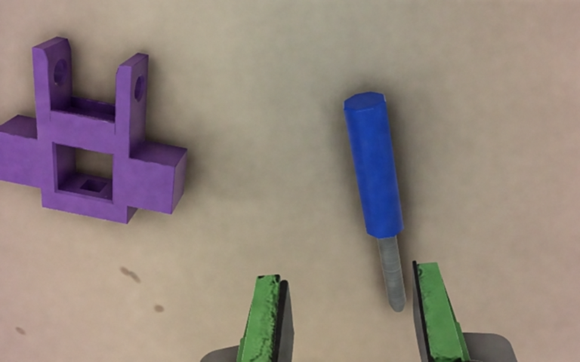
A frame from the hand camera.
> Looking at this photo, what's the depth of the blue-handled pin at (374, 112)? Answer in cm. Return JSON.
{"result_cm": 17.9}
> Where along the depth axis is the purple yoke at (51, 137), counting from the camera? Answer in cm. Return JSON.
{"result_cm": 19.8}
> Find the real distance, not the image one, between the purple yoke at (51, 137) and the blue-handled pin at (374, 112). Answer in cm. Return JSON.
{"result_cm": 12.2}
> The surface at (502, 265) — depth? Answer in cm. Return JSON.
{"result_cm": 22.6}
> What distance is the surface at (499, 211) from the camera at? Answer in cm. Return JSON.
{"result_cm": 21.4}
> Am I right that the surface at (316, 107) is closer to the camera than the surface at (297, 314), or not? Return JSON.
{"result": true}
